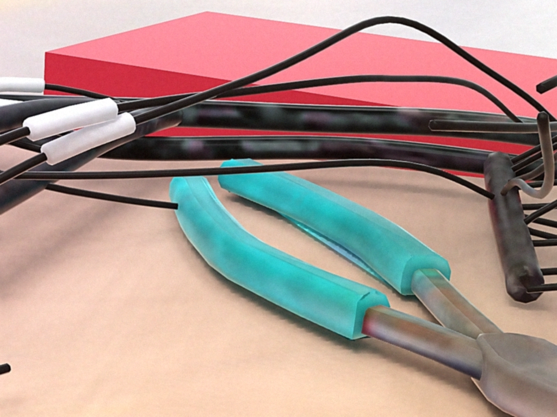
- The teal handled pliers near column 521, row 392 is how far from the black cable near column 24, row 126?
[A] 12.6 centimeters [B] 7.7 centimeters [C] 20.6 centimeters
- A
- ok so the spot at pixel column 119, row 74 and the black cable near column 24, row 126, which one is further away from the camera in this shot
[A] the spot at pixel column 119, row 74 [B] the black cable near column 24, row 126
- A
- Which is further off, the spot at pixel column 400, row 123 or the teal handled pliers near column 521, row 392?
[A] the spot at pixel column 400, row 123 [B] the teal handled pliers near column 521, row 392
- A
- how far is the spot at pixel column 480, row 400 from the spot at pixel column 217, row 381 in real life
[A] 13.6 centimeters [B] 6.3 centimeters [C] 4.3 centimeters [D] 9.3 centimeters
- B
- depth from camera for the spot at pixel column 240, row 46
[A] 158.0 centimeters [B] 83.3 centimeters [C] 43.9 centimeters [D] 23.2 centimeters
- B
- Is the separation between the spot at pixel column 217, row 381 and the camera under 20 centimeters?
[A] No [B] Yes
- A
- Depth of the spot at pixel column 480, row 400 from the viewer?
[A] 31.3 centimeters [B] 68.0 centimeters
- A
